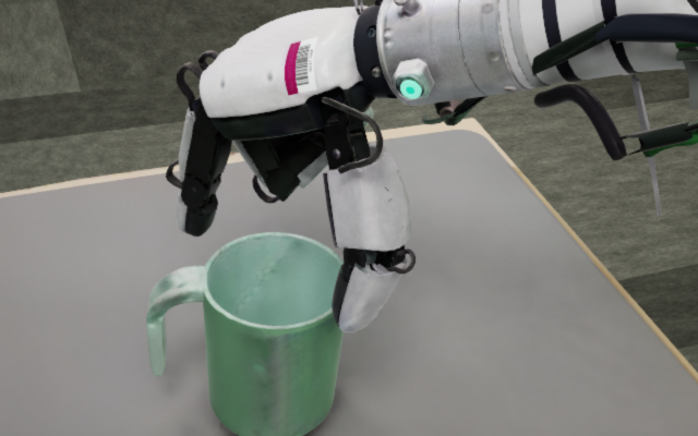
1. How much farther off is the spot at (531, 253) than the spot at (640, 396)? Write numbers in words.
Twelve centimetres.
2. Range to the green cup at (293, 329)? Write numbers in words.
Fifty centimetres.
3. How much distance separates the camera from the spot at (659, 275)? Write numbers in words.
One hundred ninety-seven centimetres.
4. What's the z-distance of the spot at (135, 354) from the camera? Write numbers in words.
Sixty-two centimetres.
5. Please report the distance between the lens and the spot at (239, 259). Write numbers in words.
Fifty-seven centimetres.
